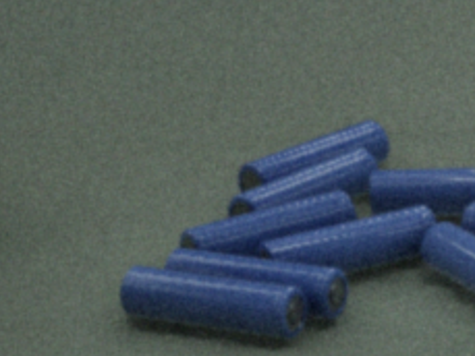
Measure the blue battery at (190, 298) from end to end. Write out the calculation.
Real size ≈ 6.7 cm
Edges: (120, 288), (306, 315)
Size in the image = √((306 - 120)² + (315 - 288)²) = 188 px
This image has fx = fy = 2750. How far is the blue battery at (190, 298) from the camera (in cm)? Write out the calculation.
Distance = focal length · real size / size in the image = 2750 · 6.7 / 188 = 98.0 cm
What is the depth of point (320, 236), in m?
0.980
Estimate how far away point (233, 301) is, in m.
0.936
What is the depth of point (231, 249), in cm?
99.1
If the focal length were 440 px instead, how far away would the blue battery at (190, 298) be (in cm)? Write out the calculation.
Distance = focal length · real size / size in the image = 440 · 6.7 / 188 = 15.7 cm
